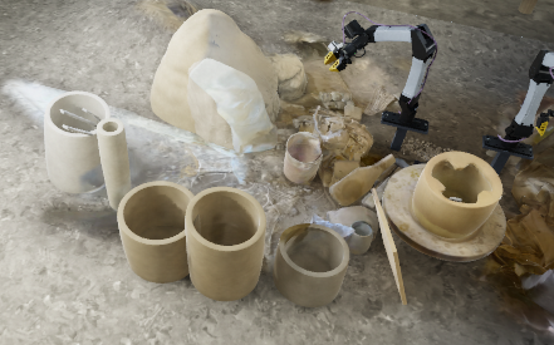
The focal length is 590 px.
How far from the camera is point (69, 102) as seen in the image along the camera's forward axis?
94.55 inches

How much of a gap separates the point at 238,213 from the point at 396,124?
0.988 meters

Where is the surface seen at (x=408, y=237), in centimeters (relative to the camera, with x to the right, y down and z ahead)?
(48.7, 24.4, 229.7)

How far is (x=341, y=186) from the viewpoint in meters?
2.572

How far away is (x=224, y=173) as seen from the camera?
265.7 cm

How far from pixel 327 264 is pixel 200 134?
0.885 metres

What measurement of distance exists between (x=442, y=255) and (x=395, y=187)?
0.339 meters

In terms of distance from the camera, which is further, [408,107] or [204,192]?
[408,107]

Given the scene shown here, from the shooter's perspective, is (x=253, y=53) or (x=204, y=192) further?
(x=253, y=53)

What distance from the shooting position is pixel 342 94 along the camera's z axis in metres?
3.086

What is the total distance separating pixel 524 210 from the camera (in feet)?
8.733

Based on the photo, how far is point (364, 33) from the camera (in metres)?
2.634

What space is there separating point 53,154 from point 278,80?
3.888ft

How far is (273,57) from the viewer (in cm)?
301.2

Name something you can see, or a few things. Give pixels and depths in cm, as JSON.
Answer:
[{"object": "pale plastic sheet", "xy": [215, 75], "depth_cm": 255.9}, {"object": "tan clay pot", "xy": [470, 186], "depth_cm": 240.1}, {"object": "tall slim pipe", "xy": [114, 153], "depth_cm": 215.1}, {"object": "thick-walled cylindrical container", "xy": [317, 266], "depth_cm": 233.4}]

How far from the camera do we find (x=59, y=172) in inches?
92.64

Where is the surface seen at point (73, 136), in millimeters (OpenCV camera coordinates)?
(-783, -141, 2208)

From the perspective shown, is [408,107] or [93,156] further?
[408,107]
